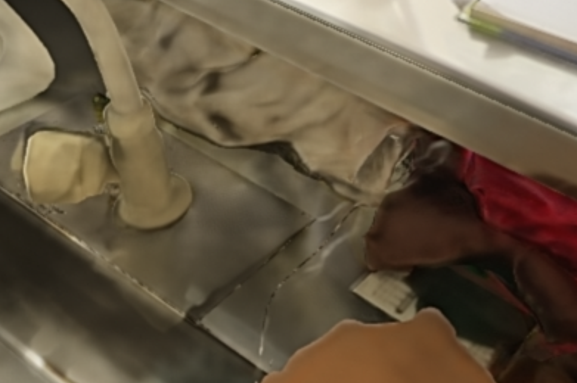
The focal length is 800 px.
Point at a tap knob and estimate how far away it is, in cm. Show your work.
Location: (83, 159)
Opposite edges: (23, 169), (113, 164)
Size in the image = √((113 − 23)² + (169 − 164)²) = 90 px
Physical size ≈ 5.6 cm
Distance = focal length × physical size / size in the image = 800 × 5.6 / 90 = 49.8 cm
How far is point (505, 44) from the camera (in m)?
0.370
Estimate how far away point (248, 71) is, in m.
0.607
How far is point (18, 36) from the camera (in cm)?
65.5
